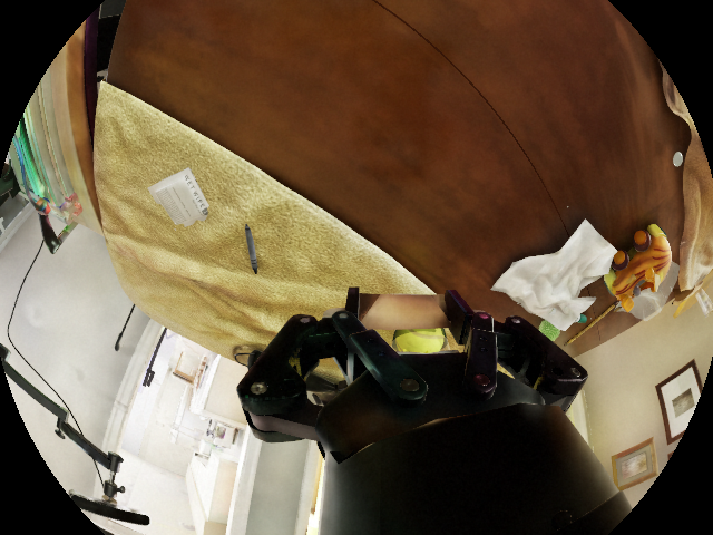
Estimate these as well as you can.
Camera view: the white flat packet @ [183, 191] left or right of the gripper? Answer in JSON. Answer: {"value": "left"}
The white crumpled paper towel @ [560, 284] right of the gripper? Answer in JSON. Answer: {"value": true}
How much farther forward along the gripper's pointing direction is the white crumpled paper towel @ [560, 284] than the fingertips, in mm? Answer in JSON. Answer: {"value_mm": 76}
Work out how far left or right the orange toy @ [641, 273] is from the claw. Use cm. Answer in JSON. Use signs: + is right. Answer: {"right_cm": 32.7}
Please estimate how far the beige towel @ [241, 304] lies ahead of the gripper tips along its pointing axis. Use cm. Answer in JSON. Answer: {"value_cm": 15.2}
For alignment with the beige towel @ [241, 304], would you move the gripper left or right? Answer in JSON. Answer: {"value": "left"}
